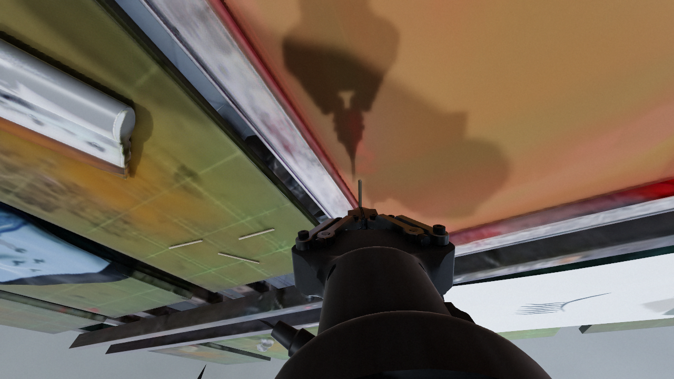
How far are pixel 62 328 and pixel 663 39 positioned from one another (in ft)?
5.314

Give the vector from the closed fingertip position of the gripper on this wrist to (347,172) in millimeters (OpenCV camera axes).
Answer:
(-12, -44, 34)

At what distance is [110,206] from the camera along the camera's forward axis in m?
0.324

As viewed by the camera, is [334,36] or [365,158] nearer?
[334,36]

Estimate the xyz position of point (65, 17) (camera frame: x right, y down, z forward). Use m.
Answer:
(-0.216, -0.137, 0.164)

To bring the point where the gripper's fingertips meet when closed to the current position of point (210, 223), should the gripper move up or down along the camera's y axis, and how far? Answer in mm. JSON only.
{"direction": "down", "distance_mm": 37}

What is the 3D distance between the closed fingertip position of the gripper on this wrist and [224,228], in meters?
0.260

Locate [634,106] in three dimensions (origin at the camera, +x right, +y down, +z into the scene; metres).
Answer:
(0.299, -0.083, 0.206)

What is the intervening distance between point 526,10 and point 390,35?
0.103 metres

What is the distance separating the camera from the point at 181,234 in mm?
375

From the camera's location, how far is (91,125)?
197 mm

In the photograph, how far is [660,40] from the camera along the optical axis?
170mm

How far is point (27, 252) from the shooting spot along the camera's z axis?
39.7cm

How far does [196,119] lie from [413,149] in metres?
0.244

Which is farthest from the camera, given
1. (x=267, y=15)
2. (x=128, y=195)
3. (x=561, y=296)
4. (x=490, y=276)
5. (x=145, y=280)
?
(x=145, y=280)

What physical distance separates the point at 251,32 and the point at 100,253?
0.617 metres

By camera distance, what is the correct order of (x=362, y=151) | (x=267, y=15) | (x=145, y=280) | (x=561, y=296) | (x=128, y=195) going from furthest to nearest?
(x=145, y=280) → (x=561, y=296) → (x=128, y=195) → (x=362, y=151) → (x=267, y=15)

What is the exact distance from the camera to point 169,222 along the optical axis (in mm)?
351

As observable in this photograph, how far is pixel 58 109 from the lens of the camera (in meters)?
0.186

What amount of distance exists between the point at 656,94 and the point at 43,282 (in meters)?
1.097

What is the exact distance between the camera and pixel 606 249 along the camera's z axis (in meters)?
0.320

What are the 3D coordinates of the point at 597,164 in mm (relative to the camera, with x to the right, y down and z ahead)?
(324, -31, 255)

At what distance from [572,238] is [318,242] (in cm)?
46.4

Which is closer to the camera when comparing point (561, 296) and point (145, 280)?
point (561, 296)

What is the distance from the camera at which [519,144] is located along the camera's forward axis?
0.237 meters

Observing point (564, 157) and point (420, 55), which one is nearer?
point (420, 55)

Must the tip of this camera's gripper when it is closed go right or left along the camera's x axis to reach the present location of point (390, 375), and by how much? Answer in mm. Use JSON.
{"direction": "left", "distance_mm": 18}
